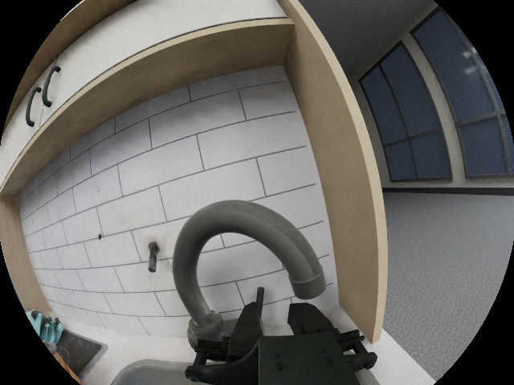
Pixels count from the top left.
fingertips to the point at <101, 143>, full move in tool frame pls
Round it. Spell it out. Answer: left: eight inches; up: six inches; forward: one inch
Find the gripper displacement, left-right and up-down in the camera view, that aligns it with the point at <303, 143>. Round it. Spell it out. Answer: right: one inch; up: six inches
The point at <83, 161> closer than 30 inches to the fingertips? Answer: yes
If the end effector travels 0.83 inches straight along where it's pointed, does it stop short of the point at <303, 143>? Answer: yes
